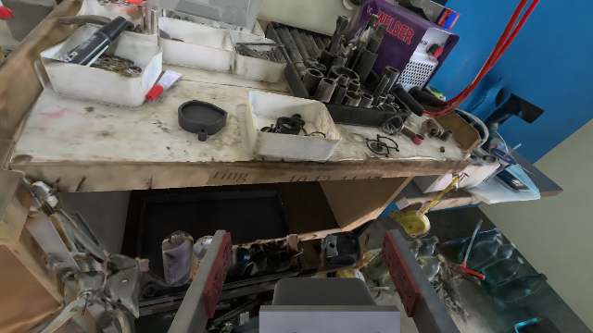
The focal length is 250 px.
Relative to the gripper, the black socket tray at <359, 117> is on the right.
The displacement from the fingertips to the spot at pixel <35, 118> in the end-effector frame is twenty-six centimetres to the left, four centimetres up and thirteen centimetres forward.
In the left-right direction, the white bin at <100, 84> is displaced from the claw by twenty-two centimetres to the left.
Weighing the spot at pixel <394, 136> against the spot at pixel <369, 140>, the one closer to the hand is the spot at pixel <369, 140>.
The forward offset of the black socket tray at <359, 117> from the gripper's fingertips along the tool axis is thirty-one centimetres.
